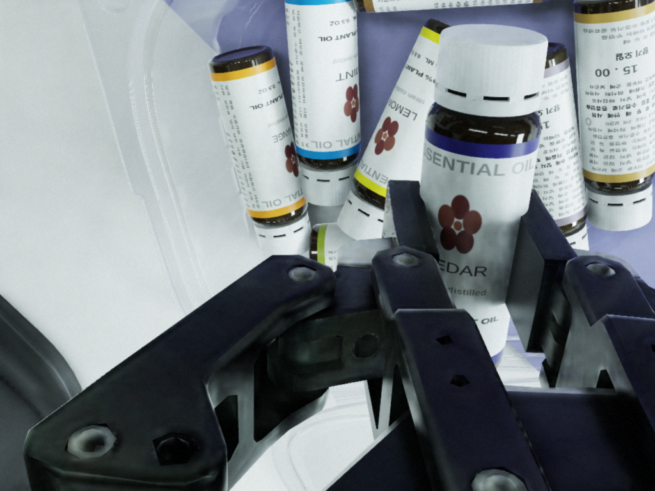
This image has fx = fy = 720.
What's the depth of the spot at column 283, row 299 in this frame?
Approximately 11.5 cm.
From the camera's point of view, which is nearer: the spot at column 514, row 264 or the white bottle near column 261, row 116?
The closer one is the spot at column 514, row 264.
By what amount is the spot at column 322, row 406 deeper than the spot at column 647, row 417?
Something like 4.2 cm.
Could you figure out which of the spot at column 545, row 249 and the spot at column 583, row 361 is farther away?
That's the spot at column 545, row 249.
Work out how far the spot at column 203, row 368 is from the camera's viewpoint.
Looks like 9.8 cm.
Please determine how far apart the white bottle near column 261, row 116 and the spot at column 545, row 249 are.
The distance is about 13.9 cm.
